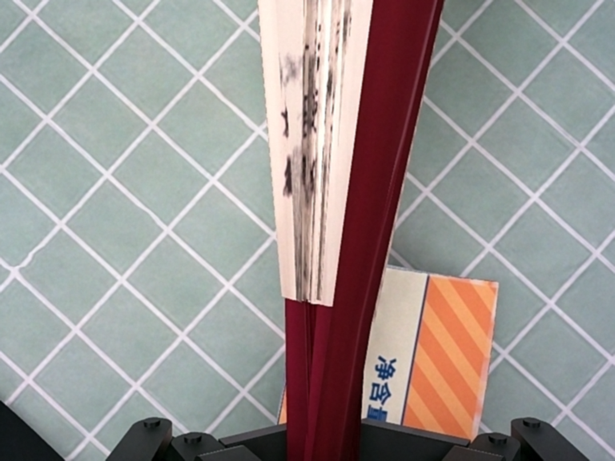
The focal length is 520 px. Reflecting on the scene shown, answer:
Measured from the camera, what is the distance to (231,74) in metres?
0.30

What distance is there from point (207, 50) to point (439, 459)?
0.802 ft

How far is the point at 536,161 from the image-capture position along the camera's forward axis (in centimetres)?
29.5

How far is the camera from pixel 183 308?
297mm

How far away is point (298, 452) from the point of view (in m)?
0.15

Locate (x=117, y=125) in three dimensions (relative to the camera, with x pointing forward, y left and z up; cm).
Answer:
(29.9, 10.9, 6.0)

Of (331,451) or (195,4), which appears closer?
(331,451)

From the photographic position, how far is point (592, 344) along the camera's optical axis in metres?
0.29

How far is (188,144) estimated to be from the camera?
298 mm

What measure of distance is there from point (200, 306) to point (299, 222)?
0.543 ft

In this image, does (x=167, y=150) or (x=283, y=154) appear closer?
(x=283, y=154)

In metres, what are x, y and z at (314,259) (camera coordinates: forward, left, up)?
(0.149, -0.002, -0.008)

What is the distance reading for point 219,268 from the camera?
297 mm

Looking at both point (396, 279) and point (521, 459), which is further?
point (396, 279)

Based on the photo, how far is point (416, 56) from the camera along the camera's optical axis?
0.12 m

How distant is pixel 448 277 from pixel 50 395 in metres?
0.23

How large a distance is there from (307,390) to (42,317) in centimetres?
20.9
